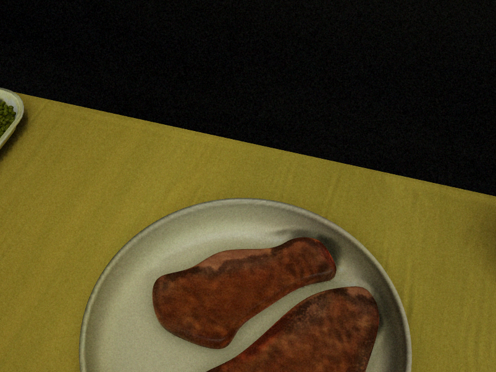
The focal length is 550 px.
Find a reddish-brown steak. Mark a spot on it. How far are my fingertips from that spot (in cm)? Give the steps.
Where the fingertips would meet: at (244, 350), depth ≈ 9.8 cm
Reddish-brown steak: at (211, 314), depth ≈ 36.7 cm
Forward = object depth - fingertip depth = 36.7 - 9.8 = 26.9 cm
Right of the fingertips ≈ -1.4 cm
Down from the fingertips ≈ 6.0 cm
Distance = √(forward² + right² + down²) = √(26.9² + (-1.4)² + 6.0²) = 27.6 cm
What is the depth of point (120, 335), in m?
0.368
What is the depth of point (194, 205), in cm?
41.0
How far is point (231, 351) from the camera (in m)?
0.361
